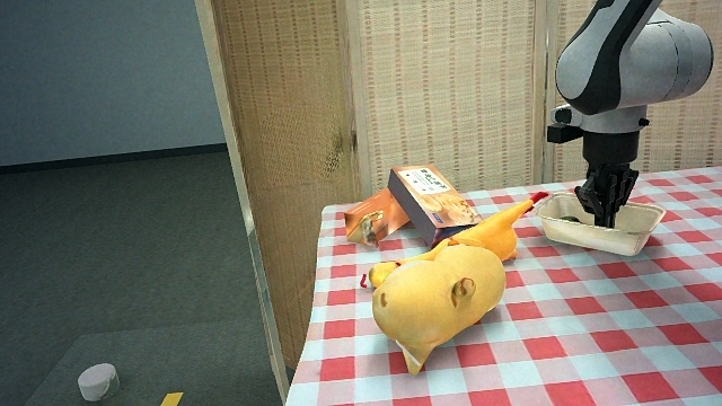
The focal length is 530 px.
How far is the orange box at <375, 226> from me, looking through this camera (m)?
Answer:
0.920
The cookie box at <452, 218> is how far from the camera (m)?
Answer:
0.863
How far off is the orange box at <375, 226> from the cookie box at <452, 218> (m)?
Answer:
0.138
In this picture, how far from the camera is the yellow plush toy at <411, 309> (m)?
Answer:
0.571
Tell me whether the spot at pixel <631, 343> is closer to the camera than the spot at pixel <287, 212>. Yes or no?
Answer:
yes
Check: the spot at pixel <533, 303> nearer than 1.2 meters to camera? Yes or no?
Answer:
yes
